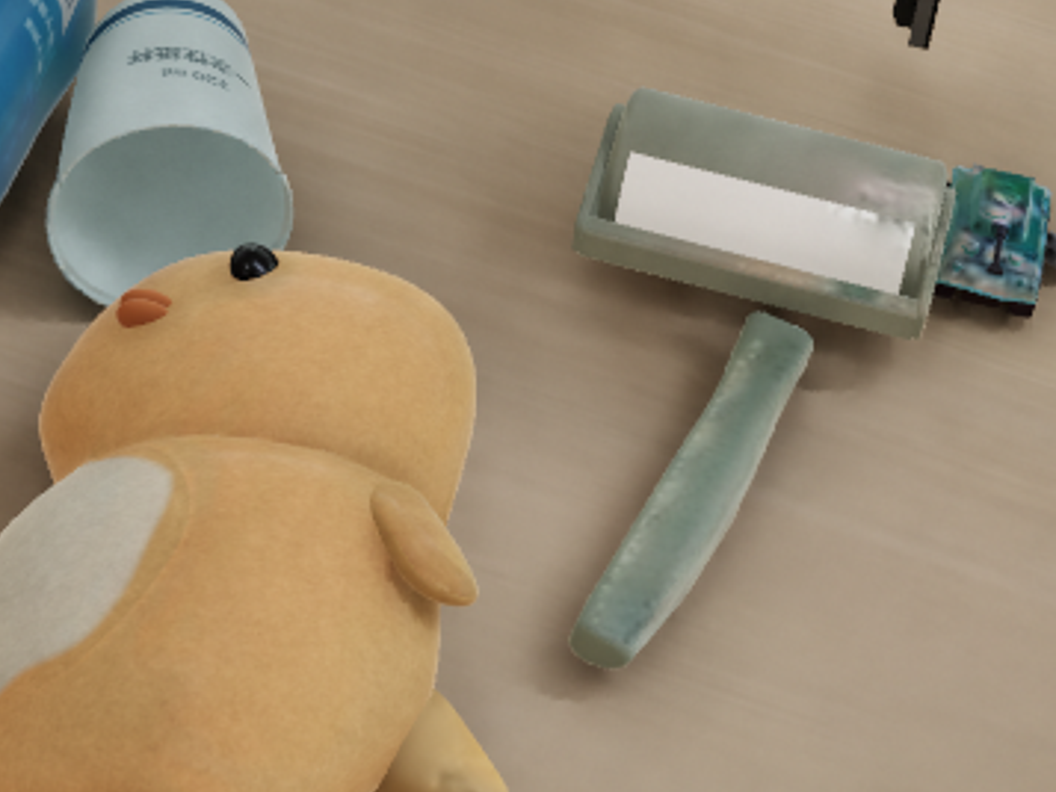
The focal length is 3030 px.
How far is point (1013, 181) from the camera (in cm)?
99.0
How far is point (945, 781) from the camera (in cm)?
86.5
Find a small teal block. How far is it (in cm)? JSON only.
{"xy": [1004, 243], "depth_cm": 97.9}
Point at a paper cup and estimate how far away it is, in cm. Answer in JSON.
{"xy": [152, 63], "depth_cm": 91.0}
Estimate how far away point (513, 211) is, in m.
0.98
